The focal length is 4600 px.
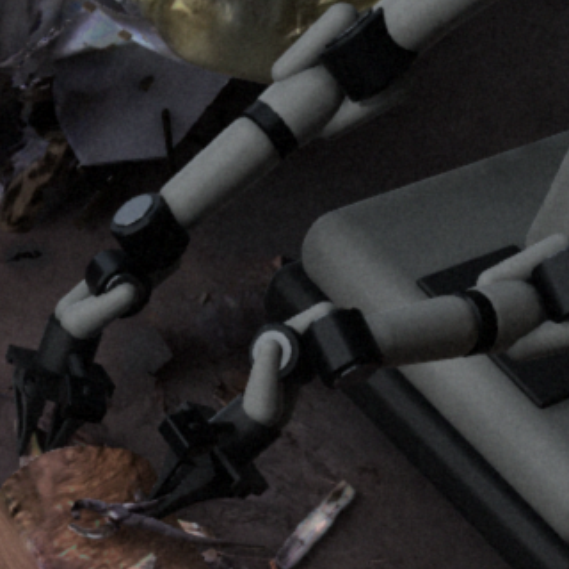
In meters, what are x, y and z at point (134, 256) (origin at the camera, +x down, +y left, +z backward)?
(-0.027, 0.149, -4.571)

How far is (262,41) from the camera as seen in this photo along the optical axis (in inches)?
185.17

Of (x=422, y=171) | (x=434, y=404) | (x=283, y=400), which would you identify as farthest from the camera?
(x=422, y=171)

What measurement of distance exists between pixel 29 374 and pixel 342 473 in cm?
39.7

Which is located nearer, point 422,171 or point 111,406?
point 111,406

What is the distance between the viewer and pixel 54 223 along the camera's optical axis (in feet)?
16.132

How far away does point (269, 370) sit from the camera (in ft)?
14.278

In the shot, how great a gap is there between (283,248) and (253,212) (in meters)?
0.058

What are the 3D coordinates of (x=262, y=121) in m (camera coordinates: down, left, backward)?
(-0.162, 0.022, -4.587)

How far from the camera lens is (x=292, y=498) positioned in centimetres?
473.6

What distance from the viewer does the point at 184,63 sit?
467.2 centimetres

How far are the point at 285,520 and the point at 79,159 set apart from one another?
443 millimetres

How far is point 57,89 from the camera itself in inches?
187.79

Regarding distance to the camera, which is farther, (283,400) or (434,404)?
(434,404)

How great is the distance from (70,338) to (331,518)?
1.156 ft

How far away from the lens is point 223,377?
4826 mm

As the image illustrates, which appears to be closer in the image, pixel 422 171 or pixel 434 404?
pixel 434 404

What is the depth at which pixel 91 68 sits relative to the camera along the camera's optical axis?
15.624 feet

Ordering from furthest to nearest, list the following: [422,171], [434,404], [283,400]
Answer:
[422,171], [434,404], [283,400]

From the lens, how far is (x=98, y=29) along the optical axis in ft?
15.535

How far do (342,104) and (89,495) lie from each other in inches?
19.70

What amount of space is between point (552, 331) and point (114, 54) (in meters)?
0.596

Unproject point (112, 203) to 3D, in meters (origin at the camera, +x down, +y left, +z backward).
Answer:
(-0.087, 0.185, -4.972)
